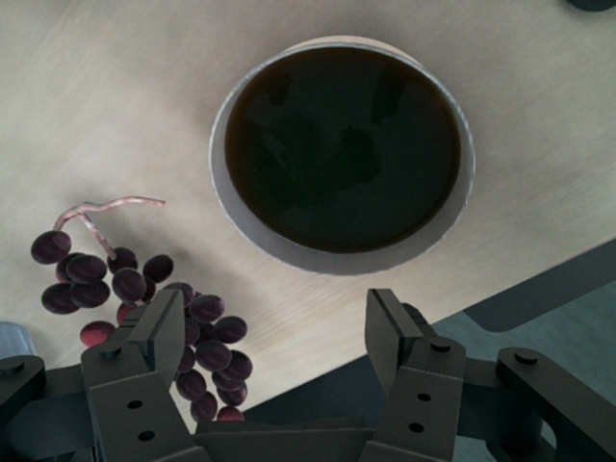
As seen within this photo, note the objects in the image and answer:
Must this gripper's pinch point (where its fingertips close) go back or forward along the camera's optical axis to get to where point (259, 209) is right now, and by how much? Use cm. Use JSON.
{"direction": "forward", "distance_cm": 8.6}

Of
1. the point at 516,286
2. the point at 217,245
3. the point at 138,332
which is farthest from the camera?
the point at 516,286

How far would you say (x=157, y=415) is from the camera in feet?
0.251

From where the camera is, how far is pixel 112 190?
29.8cm

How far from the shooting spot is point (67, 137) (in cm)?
27.8

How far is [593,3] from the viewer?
0.638 ft

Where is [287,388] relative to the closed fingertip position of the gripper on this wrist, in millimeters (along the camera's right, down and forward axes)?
(-8, 108, 254)

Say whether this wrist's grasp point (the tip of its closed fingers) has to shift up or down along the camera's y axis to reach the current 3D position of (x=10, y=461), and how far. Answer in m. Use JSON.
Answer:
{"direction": "down", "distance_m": 0.019}

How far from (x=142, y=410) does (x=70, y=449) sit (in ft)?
0.124

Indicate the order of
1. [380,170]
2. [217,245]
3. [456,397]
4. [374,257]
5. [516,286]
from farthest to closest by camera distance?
[516,286] > [217,245] > [374,257] > [380,170] > [456,397]

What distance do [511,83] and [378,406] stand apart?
449mm

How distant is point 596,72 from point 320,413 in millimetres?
395

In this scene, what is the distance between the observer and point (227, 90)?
0.816 ft

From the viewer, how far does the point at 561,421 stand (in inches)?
3.48

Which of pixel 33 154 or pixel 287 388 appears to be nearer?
pixel 33 154

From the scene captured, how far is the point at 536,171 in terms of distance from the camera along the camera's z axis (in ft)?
0.839

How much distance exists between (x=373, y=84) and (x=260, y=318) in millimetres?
215

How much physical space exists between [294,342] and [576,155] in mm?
232

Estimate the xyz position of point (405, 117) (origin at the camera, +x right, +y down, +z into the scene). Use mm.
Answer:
(42, -48, 201)

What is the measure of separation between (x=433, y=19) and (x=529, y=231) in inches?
5.45

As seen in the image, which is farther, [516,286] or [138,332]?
[516,286]

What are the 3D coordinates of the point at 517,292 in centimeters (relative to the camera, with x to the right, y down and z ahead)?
(46.4, 13.5, 103.8)

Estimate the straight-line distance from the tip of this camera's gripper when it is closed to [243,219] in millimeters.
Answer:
90

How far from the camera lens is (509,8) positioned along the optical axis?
0.687ft

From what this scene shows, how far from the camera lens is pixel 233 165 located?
22.5 cm

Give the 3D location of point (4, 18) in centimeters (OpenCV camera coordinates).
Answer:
(-15.5, -10.8, 23.9)
